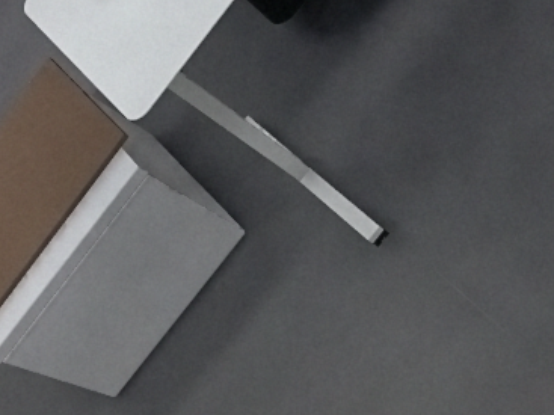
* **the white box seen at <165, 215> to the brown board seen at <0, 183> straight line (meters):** 0.5
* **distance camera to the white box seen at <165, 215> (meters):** 2.2
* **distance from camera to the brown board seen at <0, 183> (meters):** 2.4
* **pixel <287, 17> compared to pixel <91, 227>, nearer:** pixel <91, 227>
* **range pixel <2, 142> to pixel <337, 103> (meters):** 0.9
